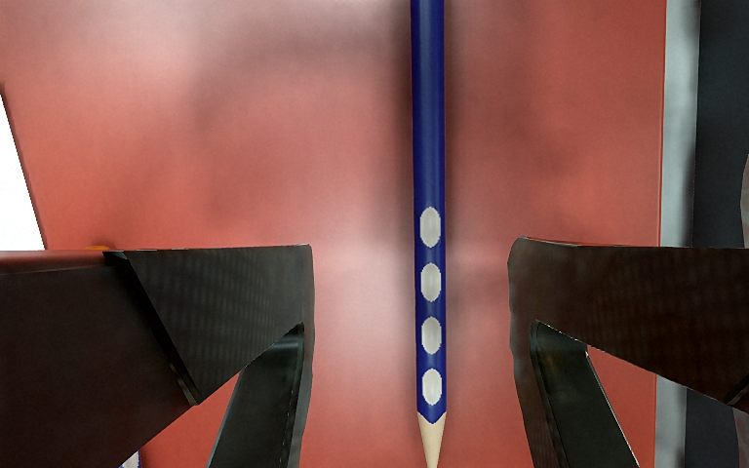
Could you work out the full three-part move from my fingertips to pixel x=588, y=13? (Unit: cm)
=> 4.4 cm right, 3.6 cm up and 6.6 cm forward, gripper frame.
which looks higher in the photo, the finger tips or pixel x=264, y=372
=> In the photo, the finger tips appear higher than pixel x=264, y=372.
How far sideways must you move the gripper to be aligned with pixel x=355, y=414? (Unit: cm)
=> That's 1.1 cm left.
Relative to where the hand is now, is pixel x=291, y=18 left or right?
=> Left, no doubt.
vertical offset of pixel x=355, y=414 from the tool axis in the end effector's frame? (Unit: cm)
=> The TCP, moving up or down in the end effector's frame to center on pixel x=355, y=414, needs to go 6.4 cm down.
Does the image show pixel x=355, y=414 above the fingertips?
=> No.
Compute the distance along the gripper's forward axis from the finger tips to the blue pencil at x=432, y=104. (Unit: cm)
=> 5.6 cm ahead.
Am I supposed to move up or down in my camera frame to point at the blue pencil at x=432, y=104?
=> Go up to aim at the blue pencil at x=432, y=104.
